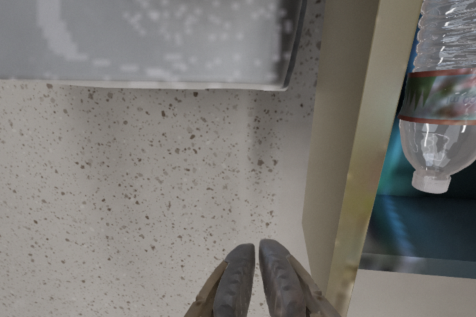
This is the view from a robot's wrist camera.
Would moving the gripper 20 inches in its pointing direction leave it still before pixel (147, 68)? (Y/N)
N
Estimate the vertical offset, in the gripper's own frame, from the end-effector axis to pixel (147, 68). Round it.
4 inches up
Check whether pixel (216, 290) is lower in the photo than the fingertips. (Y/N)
Y
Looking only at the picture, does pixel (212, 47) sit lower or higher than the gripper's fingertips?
higher
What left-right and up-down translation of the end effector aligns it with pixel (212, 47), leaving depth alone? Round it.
2 inches to the left; 5 inches up
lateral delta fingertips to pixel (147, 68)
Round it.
6 inches to the left
